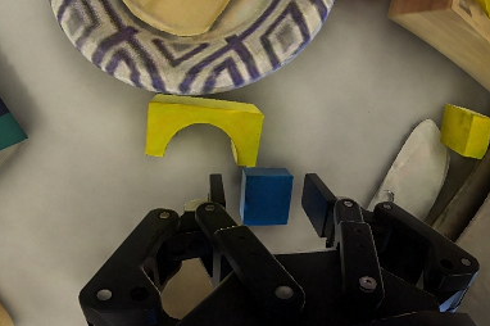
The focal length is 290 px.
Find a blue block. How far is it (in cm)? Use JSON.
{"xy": [268, 202], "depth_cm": 17.0}
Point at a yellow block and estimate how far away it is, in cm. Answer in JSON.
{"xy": [158, 131], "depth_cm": 14.7}
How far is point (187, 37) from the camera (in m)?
0.158
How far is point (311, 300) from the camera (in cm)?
7.2
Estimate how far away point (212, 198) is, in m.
0.134
